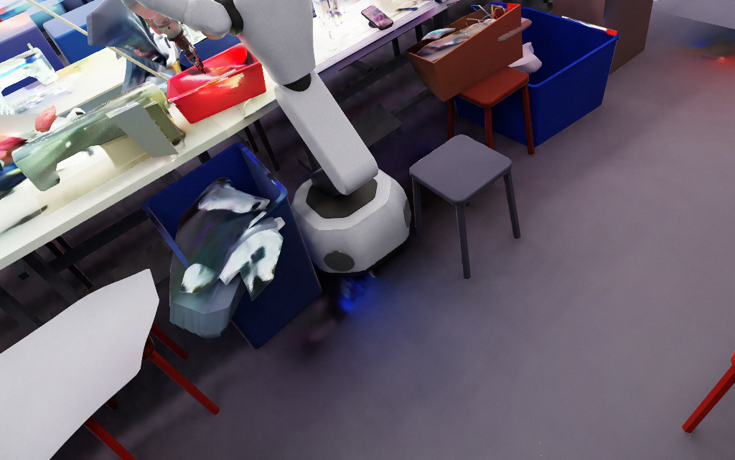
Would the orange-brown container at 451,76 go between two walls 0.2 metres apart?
No
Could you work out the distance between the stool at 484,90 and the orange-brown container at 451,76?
Looks like 0.18 metres.
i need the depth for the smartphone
2.45 metres, roughly.
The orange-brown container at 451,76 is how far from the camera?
It's 2.36 metres away.
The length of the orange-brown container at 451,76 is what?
Around 0.54 metres long.
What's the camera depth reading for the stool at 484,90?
Roughly 2.42 metres.
